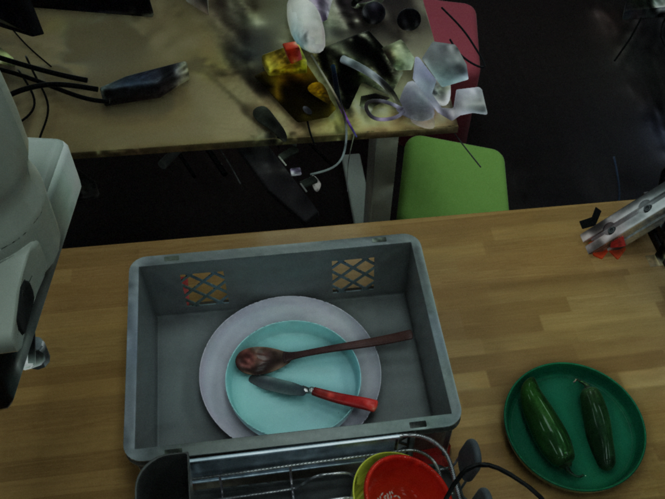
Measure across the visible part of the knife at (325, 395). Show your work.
Real size ≈ 18.4 cm
Opposite edges: (248, 379), (377, 407)
Size in the image = √((377 − 248)² + (407 − 379)²) = 132 px
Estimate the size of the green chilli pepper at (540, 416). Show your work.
Real size ≈ 13.1 cm
Opposite edges: (523, 382), (570, 475)
Size in the image = √((570 − 523)² + (475 − 382)²) = 104 px
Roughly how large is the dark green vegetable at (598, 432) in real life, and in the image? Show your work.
Real size ≈ 11.8 cm
Opposite edges: (587, 383), (608, 470)
Size in the image = √((608 − 587)² + (470 − 383)²) = 89 px
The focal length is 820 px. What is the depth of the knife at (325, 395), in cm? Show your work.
Depth = focal length × real size ÷ size in the image = 820 × 18.4 ÷ 132 = 114.3 cm
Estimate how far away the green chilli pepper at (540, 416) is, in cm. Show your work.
Depth = focal length × real size ÷ size in the image = 820 × 13.1 ÷ 104 = 103.3 cm
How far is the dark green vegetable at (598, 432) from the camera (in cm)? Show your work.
Depth = focal length × real size ÷ size in the image = 820 × 11.8 ÷ 89 = 108.7 cm
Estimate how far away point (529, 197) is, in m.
2.370
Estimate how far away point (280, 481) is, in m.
1.008
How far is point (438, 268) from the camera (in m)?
1.261
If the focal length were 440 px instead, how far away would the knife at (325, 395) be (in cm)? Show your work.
Depth = focal length × real size ÷ size in the image = 440 × 18.4 ÷ 132 = 61.3 cm
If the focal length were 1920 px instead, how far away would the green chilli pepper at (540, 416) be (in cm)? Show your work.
Depth = focal length × real size ÷ size in the image = 1920 × 13.1 ÷ 104 = 241.8 cm
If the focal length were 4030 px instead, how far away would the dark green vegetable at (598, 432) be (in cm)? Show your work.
Depth = focal length × real size ÷ size in the image = 4030 × 11.8 ÷ 89 = 534.3 cm
